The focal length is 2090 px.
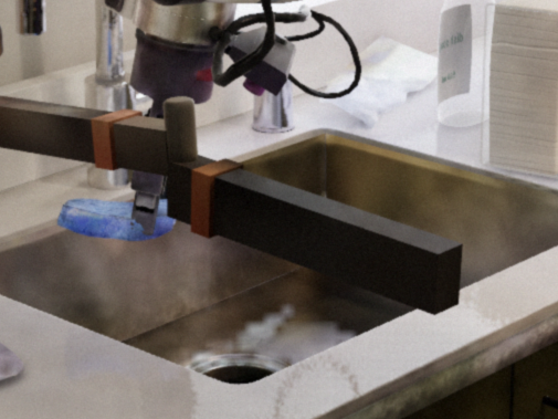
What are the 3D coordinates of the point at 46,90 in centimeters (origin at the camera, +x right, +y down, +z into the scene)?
(-24.1, -12.4, 216.7)

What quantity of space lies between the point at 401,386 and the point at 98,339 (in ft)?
0.879

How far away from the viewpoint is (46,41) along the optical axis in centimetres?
218.2

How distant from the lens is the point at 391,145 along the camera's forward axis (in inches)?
90.00

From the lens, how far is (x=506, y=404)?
1882 mm

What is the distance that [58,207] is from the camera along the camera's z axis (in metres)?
2.108

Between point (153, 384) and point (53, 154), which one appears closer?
point (53, 154)

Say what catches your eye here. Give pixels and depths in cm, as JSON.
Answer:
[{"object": "beige rectangular box", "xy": [515, 76], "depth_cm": 216.3}, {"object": "blue sponge", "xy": [98, 221], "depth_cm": 186.2}]

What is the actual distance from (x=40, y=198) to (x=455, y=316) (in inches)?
20.14

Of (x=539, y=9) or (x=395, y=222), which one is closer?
(x=395, y=222)

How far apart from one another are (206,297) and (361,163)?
0.232 meters

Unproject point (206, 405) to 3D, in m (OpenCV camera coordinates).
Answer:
(-0.058, 0.156, 1.666)

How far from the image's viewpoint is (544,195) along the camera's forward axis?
2.152m

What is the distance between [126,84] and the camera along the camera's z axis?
2.124 metres

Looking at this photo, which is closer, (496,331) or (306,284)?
(496,331)

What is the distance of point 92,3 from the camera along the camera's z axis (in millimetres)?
2217

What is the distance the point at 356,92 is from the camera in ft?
7.801

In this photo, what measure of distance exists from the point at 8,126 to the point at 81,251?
684mm
